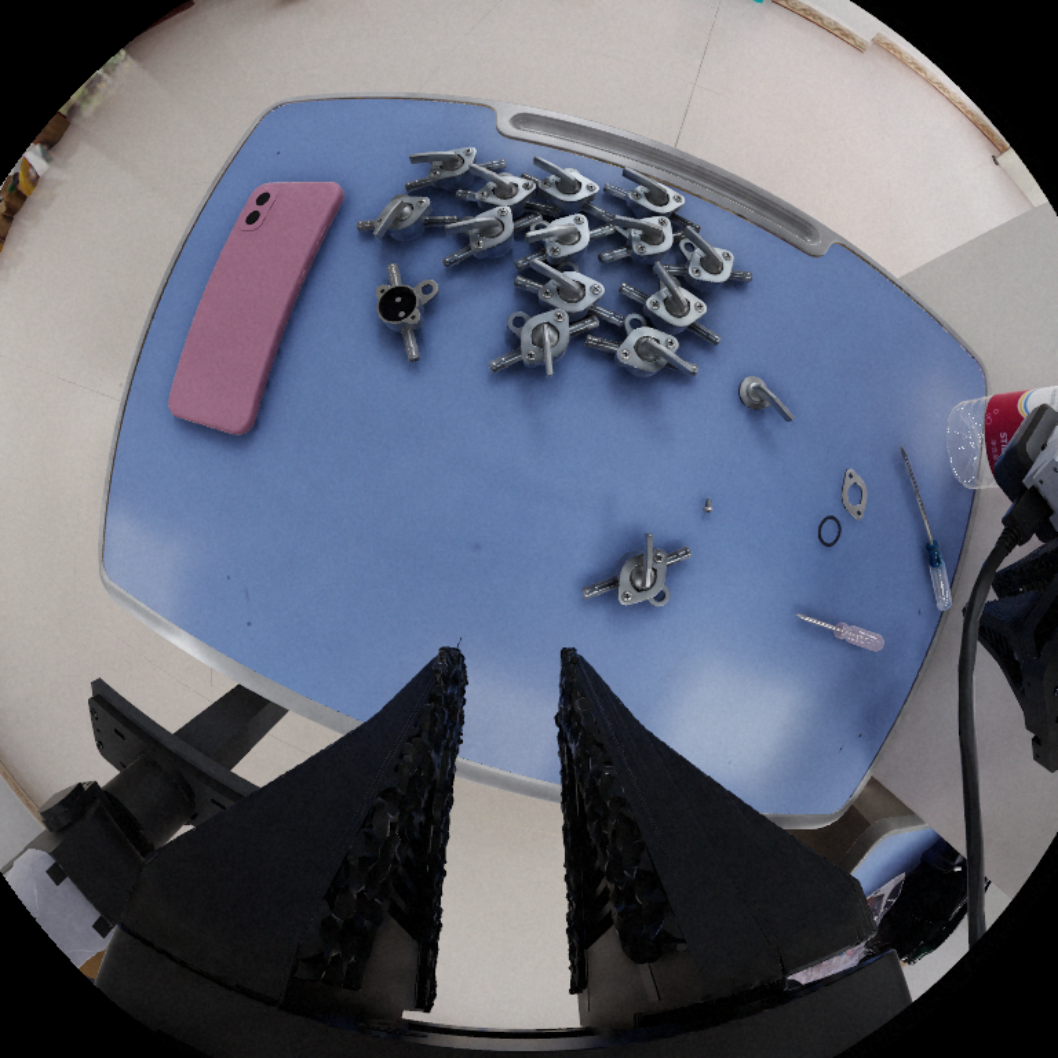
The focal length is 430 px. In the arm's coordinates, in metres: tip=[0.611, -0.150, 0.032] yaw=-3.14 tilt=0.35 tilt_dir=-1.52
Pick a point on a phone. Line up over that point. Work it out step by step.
Phone: pixel (221, 375)
Going straight down, the gripper lands at: (520, 571)
Offset right in the picture ~ -0.168 m
Offset up in the picture ~ 0.099 m
Picture right, in the arm's axes = (cos(yaw), sin(yaw)) = (cos(-3.14), sin(-3.14)) = (-1.000, -0.002)
Picture up, in the arm's axes = (-sin(yaw), cos(yaw)) = (0.002, -1.000)
Move = offset right * picture right + offset up * picture up = -0.168 * (-1.000, -0.002) + 0.099 * (0.002, -1.000) = (0.168, -0.099) m
Target = tip + move = (0.611, -0.150) + (0.168, -0.099) = (0.779, -0.249) m
Distance to move = sqrt(0.168**2 + (-0.099)**2) = 0.195 m
Lined up before moving (within 0.02 m)? 0.195 >= 0.02, so no
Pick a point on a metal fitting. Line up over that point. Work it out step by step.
Metal fitting: pixel (638, 573)
Going straight down, the gripper lands at: (520, 571)
Offset right in the picture ~ 0.052 m
Offset up in the picture ~ 0.004 m
Picture right, in the arm's axes = (cos(yaw), sin(yaw)) = (cos(-3.14), sin(-3.14)) = (-1.000, -0.002)
Picture up, in the arm's axes = (-sin(yaw), cos(yaw)) = (0.002, -1.000)
Move = offset right * picture right + offset up * picture up = 0.052 * (-1.000, -0.002) + 0.004 * (0.002, -1.000) = (-0.052, -0.004) m
Target = tip + move = (0.611, -0.150) + (-0.052, -0.004) = (0.559, -0.154) m
Distance to move = sqrt((-0.052)**2 + (-0.004)**2) = 0.052 m
Lined up before moving (within 0.02 m)? 0.052 >= 0.02, so no
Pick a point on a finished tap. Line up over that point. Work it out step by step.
Finished tap: pixel (577, 193)
Going straight down, the gripper lands at: (520, 571)
Offset right in the picture ~ 0.020 m
Offset up in the picture ~ 0.192 m
Picture right, in the arm's axes = (cos(yaw), sin(yaw)) = (cos(-3.14), sin(-3.14)) = (-1.000, -0.002)
Picture up, in the arm's axes = (-sin(yaw), cos(yaw)) = (0.002, -1.000)
Move = offset right * picture right + offset up * picture up = 0.020 * (-1.000, -0.002) + 0.192 * (0.002, -1.000) = (-0.020, -0.192) m
Target = tip + move = (0.611, -0.150) + (-0.020, -0.192) = (0.591, -0.342) m
Distance to move = sqrt((-0.020)**2 + (-0.192)**2) = 0.193 m
Lined up before moving (within 0.02 m)? 0.193 >= 0.02, so no
